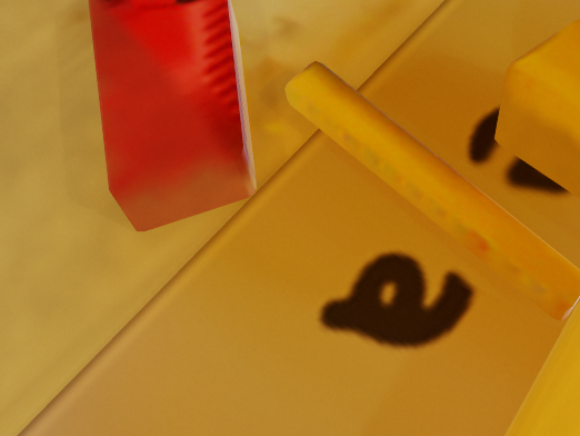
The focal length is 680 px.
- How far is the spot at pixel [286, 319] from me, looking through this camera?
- 169mm
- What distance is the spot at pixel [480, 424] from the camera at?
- 148mm
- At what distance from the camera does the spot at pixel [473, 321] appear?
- 161mm
